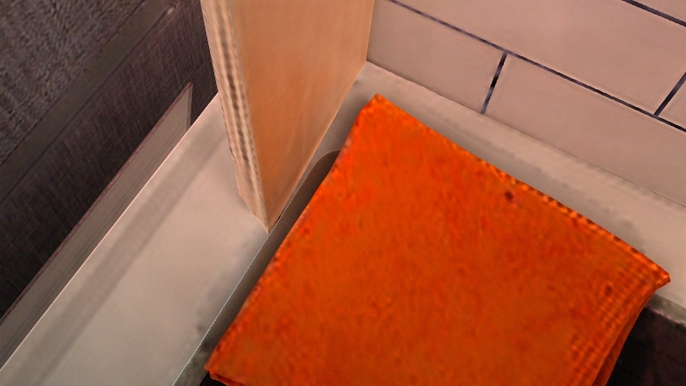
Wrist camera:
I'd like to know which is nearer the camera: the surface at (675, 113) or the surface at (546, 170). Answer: The surface at (675, 113).
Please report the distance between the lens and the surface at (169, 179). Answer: 24.5 cm.
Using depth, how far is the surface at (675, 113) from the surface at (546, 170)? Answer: 4.9 cm.
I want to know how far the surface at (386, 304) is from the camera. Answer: 21.4 cm.
